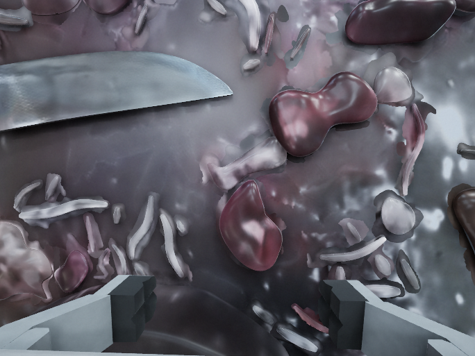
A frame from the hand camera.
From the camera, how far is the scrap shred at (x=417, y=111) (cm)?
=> About 15.6 cm.
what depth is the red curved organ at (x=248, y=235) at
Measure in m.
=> About 0.161 m.
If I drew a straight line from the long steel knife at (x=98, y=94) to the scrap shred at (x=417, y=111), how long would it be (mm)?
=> About 257 mm.
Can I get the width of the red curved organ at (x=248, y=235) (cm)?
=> About 5.5 cm.
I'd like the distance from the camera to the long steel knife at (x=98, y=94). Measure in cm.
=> About 16.1 cm.
